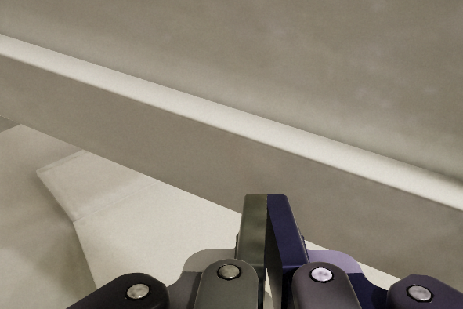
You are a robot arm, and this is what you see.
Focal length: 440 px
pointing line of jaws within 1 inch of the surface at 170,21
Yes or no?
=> no
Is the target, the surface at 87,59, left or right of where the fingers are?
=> left
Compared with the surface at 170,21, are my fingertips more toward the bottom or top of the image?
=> bottom
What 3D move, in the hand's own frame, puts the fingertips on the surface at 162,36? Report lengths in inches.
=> 1.4 left, then 2.1 up, then 1.3 forward
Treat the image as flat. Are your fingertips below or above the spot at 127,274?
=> above
